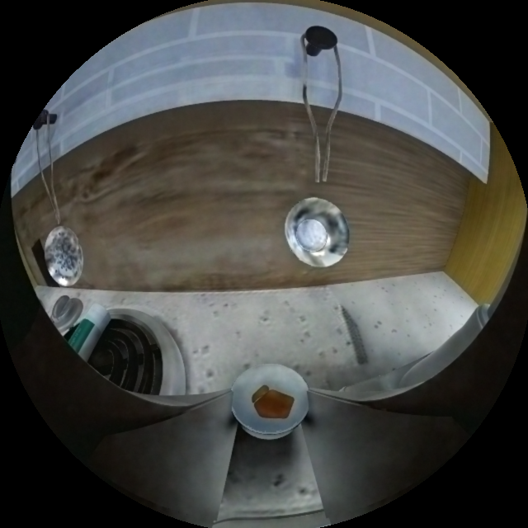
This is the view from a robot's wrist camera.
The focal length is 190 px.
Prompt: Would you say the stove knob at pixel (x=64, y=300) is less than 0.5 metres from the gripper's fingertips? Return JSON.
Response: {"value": true}

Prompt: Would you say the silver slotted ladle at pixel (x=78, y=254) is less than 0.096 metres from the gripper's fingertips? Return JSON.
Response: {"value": false}

